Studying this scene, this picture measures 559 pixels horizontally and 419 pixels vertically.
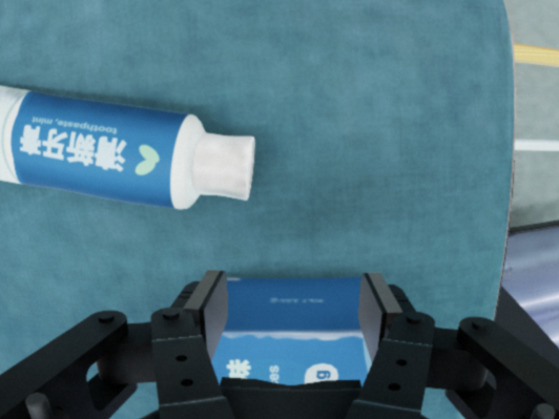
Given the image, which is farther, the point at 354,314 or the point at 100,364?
the point at 354,314

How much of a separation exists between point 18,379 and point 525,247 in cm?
85.9

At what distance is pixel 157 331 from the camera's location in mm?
99

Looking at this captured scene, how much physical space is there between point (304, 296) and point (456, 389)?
0.332ft

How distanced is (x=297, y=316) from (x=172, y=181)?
8.1 cm

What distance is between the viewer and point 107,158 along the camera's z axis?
6.41 inches

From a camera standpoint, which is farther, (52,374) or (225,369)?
(225,369)

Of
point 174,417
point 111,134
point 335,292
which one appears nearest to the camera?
point 174,417

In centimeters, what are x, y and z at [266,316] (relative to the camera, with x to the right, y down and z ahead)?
(-0.6, 4.9, 17.5)

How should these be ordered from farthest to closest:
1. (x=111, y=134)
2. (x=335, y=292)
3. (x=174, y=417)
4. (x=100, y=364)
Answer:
(x=335, y=292)
(x=111, y=134)
(x=100, y=364)
(x=174, y=417)

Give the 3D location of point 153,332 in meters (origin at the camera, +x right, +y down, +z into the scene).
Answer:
(-0.033, 0.033, 0.098)

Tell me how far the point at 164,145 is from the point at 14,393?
116 millimetres

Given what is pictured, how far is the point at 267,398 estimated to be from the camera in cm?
7.5

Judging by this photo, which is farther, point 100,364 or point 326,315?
point 326,315

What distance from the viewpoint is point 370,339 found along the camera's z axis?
127 millimetres

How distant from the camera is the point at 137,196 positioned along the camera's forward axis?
0.17 metres

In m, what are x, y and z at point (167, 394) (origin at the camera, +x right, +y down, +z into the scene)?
(-0.021, 0.035, 0.066)

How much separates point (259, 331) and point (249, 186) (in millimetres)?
68

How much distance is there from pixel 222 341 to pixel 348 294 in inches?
2.62

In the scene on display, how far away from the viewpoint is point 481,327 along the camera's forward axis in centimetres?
9.5

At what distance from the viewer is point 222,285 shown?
0.14 m

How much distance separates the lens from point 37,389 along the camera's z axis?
0.07 meters

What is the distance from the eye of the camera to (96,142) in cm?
16.3
